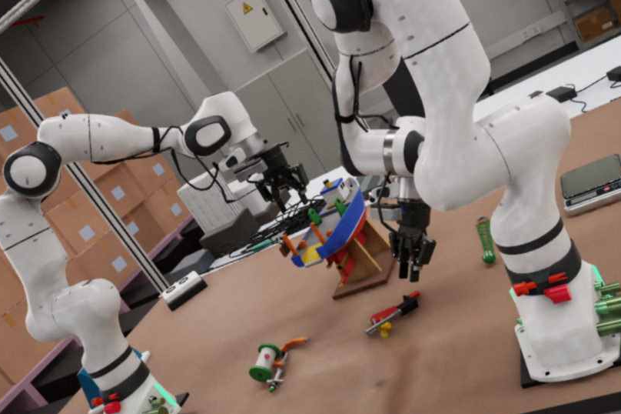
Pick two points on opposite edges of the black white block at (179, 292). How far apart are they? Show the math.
Actual size ≈ 16.5 cm
Opposite edges: (166, 303), (201, 277)
Size in pixels = sqrt((201 - 166)^2 + (303 - 277)^2) = 44 px
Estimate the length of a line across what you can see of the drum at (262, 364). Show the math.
Actual size ≈ 9.2 cm
Opposite edges: (257, 380), (271, 344)
Size in pixels = sqrt((271 - 257)^2 + (380 - 344)^2) = 39 px
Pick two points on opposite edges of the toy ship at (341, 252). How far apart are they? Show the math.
Actual size ≈ 24.7 cm
Opposite edges: (320, 212), (361, 291)
Size in pixels = sqrt((361 - 320)^2 + (291 - 212)^2) = 89 px
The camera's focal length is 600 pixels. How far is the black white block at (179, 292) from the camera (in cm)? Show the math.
Depth = focal length * actual size / size in pixels = 600 * 16.5 / 44 = 225.0 cm
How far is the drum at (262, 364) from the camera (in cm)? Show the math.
Depth = focal length * actual size / size in pixels = 600 * 9.2 / 39 = 141.5 cm
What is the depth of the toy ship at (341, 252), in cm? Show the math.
Depth = focal length * actual size / size in pixels = 600 * 24.7 / 89 = 166.5 cm
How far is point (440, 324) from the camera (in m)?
1.252
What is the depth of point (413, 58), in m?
0.868
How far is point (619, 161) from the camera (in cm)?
139.0
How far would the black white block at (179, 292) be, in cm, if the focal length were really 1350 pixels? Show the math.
Depth = focal length * actual size / size in pixels = 1350 * 16.5 / 44 = 506.2 cm
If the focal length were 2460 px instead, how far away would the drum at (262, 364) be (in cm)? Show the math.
Depth = focal length * actual size / size in pixels = 2460 * 9.2 / 39 = 580.3 cm
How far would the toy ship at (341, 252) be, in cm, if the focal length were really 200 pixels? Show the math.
Depth = focal length * actual size / size in pixels = 200 * 24.7 / 89 = 55.5 cm
